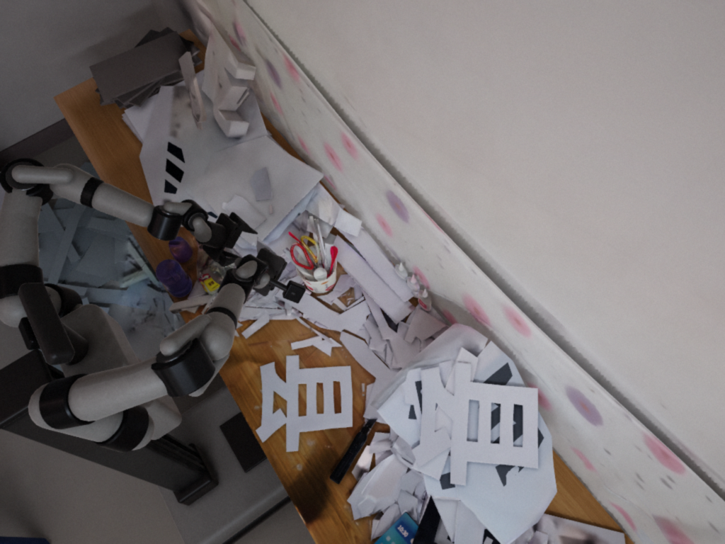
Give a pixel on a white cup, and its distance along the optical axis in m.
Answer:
[327, 285], 1.646 m

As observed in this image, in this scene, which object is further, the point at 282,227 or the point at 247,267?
the point at 282,227

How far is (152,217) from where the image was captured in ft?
3.956

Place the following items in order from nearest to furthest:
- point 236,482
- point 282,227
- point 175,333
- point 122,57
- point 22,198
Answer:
point 175,333 → point 22,198 → point 282,227 → point 236,482 → point 122,57

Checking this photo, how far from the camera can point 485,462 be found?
3.884 ft

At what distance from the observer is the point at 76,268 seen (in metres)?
2.681

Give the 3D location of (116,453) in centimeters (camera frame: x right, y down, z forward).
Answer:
(-61.8, 45.6, 142.1)

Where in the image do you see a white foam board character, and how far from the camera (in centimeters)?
[314, 420], 150.7 centimeters

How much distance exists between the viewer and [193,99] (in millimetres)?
1841

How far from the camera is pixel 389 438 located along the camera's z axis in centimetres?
145.6

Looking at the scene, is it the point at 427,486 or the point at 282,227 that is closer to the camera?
the point at 427,486

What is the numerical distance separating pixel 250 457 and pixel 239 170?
3.271 feet

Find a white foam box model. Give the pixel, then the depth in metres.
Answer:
(226, 83), 1.874 metres

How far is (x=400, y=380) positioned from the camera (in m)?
1.308

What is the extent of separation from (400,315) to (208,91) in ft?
3.586

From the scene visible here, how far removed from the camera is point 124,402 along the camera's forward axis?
0.934 metres

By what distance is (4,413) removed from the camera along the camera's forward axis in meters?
1.067

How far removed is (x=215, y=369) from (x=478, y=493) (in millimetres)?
599

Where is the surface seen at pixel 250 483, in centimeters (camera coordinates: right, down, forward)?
(-38.7, 73.3, 196.2)

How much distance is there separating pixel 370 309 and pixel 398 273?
13.3 cm
